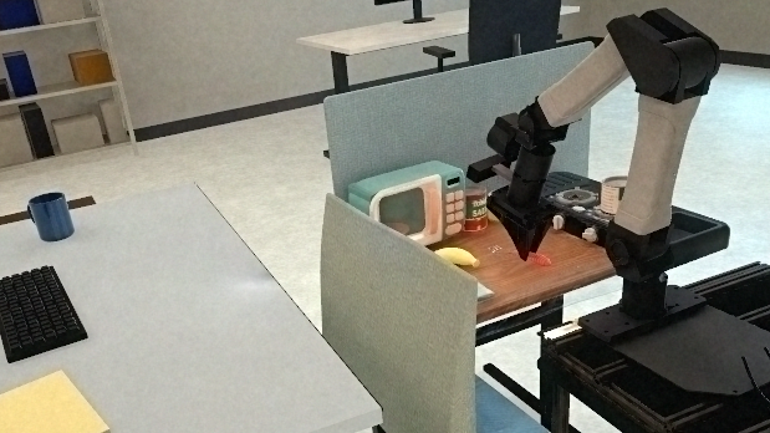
larger camera distance the black keyboard or the mug = mug
true width of the mug (centimeters) = 8
